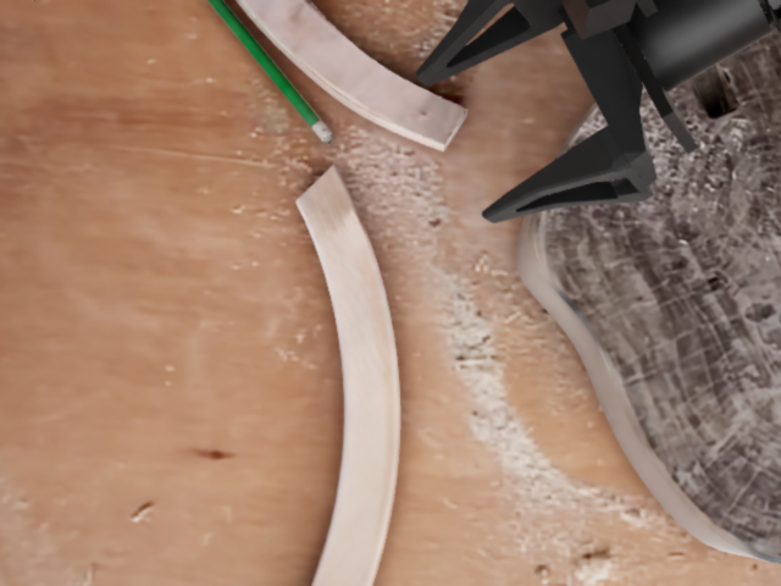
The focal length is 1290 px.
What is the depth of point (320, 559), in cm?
75.6
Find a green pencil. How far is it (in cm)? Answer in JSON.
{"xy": [288, 92], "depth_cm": 81.2}
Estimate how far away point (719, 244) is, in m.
0.738
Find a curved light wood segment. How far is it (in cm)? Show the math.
Pixel: (393, 99)
Edges: (328, 92), (358, 48)
Size in the image = sqrt((358 - 328)^2 + (92 - 48)^2) = 53 px
True size: about 3.3 cm
Distance from the camera = focal length * true size / size in the image = 1290 * 3.3 / 53 = 80.3 cm
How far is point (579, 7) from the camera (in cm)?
51.4
